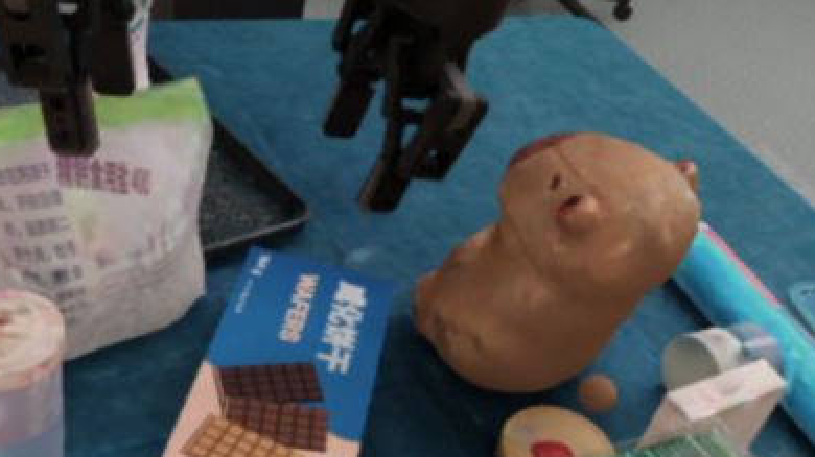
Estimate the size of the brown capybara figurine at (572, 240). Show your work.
Physical size ≈ 18.1 cm
Edges: (466, 379), (644, 148)
Apparent size = √((644 - 466)² + (379 - 148)²) = 292 px
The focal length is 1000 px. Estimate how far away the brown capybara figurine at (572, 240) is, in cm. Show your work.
Distance from the camera = focal length × physical size / apparent size = 1000 × 18.1 / 292 = 62.0 cm
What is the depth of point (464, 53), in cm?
51.6
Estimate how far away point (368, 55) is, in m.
0.573
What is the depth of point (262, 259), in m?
0.648
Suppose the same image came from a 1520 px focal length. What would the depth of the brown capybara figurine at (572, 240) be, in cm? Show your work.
Distance from the camera = focal length × physical size / apparent size = 1520 × 18.1 / 292 = 94.2 cm
